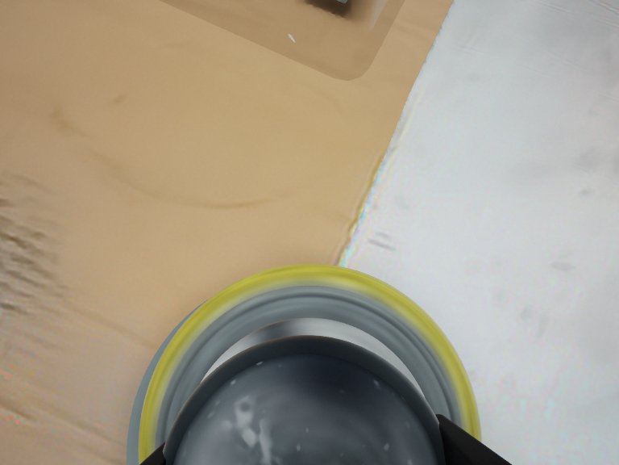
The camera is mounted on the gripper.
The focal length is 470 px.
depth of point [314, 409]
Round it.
4 inches
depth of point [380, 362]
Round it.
4 inches
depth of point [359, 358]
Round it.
4 inches
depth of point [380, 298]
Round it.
6 inches
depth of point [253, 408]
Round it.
4 inches
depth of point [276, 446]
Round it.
3 inches
